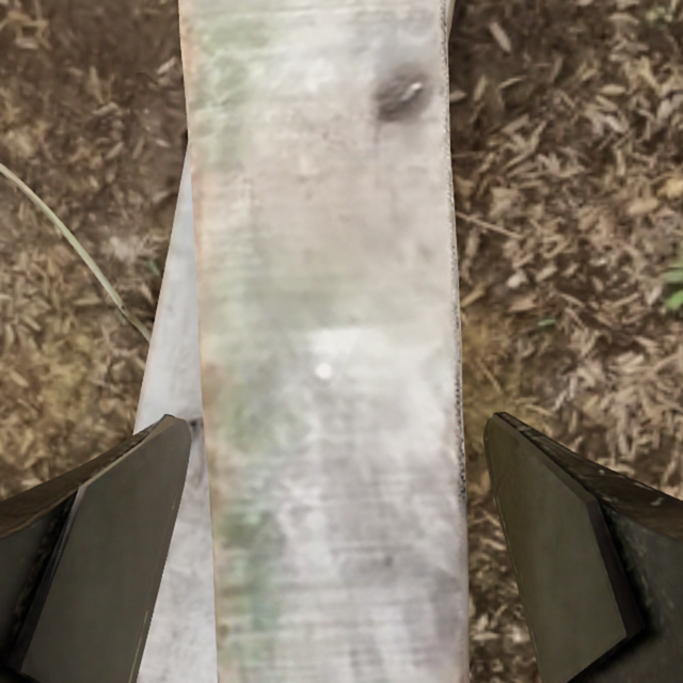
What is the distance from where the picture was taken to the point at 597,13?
17.3cm

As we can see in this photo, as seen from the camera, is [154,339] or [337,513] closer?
[337,513]

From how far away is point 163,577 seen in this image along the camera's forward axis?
0.176 meters

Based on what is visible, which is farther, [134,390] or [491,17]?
[134,390]

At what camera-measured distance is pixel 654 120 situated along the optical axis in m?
0.173

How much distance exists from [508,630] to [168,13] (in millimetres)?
256

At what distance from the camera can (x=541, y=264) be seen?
0.179m

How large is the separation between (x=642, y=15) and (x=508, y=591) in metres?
0.200

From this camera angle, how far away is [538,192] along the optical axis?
178 millimetres

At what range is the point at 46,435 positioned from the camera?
8.09 inches

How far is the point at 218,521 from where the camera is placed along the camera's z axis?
5.02 inches

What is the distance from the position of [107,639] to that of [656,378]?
175 mm

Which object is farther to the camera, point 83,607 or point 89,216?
point 89,216

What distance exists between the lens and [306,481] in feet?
0.417

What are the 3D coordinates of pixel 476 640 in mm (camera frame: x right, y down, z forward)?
(49, 109, 191)

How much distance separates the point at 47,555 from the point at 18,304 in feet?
0.498

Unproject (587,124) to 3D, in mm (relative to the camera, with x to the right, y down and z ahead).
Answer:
(82, -72, 175)
